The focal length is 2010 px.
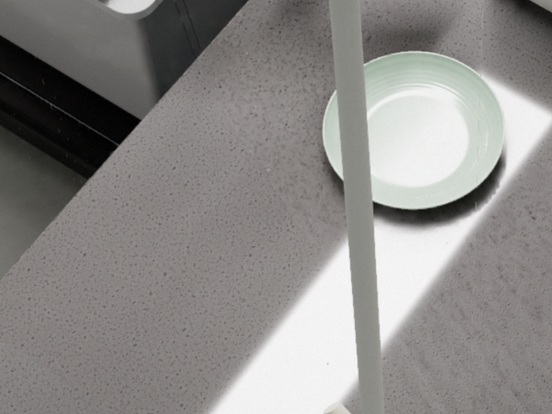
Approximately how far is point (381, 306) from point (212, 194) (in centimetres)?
22.4

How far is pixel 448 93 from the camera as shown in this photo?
217.9 cm

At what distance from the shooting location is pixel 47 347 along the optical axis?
6.805 feet

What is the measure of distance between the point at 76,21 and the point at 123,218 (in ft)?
2.568

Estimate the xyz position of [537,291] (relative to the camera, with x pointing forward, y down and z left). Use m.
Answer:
(2.065, 0.087, -0.269)

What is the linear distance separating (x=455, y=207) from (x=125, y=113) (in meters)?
1.024

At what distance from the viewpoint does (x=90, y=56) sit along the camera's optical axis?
115.35 inches

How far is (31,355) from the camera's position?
81.53 inches

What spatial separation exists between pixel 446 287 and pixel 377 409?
3.278 ft

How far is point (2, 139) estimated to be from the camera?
3.191 meters

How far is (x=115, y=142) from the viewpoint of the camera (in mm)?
3022

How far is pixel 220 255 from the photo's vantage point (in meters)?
2.110

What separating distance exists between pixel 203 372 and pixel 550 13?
1.864 ft

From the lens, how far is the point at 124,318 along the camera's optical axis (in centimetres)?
208.3

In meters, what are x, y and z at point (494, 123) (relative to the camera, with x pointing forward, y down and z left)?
(2.146, -0.090, -0.234)

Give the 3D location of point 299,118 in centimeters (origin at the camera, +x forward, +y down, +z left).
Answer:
(218.4, -9.6, -2.6)

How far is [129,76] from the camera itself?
289.8cm
